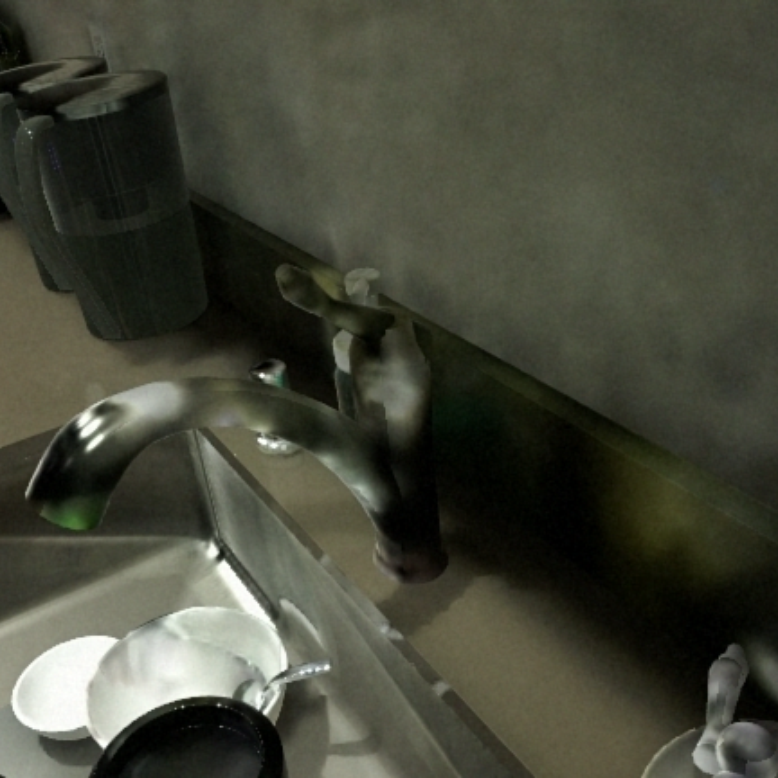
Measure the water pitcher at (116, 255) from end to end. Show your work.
True size ≈ 23.7 cm
Edges: (90, 117), (133, 340)
Size in the image = √((133 - 90)² + (340 - 117)²) = 227 px
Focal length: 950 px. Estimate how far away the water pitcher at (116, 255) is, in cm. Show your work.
Depth = focal length × true size / size in the image = 950 × 23.7 / 227 = 99.2 cm
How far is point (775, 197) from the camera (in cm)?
41.6
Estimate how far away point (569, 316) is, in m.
0.573
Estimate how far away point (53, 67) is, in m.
1.117
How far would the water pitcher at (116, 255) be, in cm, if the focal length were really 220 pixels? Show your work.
Depth = focal length × true size / size in the image = 220 × 23.7 / 227 = 23.0 cm
